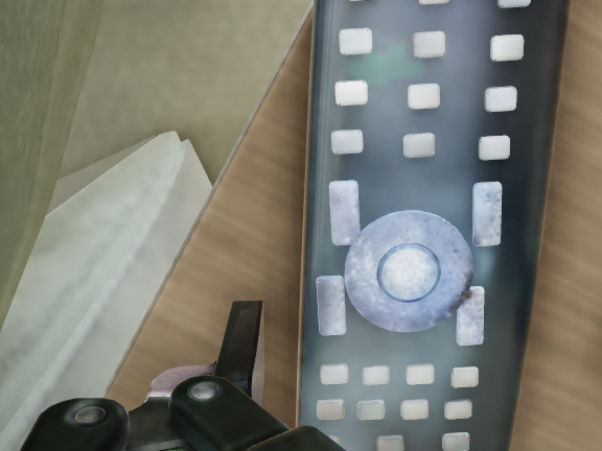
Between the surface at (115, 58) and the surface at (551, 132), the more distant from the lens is the surface at (115, 58).
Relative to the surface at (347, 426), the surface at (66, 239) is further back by 24.6 centimetres.
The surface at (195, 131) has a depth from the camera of 75.4 centimetres.
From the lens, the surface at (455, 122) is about 14.2 centimetres away.
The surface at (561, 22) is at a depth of 13.7 centimetres.
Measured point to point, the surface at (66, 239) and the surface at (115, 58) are 37.0 centimetres apart.
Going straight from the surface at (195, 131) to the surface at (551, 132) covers 63.8 centimetres.
